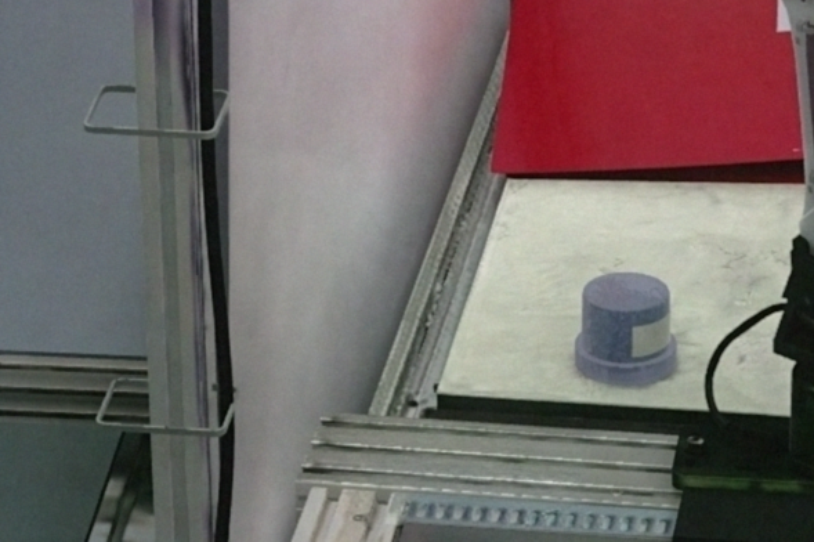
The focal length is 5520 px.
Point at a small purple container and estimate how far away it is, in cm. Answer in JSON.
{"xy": [626, 317], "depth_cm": 342.2}
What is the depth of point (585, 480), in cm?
332.2
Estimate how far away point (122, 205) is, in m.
3.652
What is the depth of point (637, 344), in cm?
343.1
